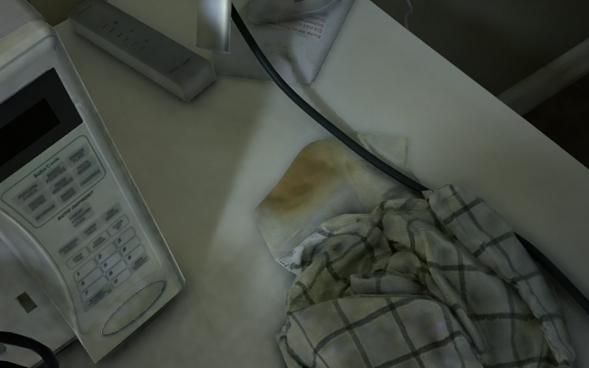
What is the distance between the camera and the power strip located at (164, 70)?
82.3 cm.
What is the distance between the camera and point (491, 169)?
70.9 cm.
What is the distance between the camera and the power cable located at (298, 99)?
75.0 cm.
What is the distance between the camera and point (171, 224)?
72.5 cm.
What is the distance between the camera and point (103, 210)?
53.8 cm.
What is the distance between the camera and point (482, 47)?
157.8 cm.
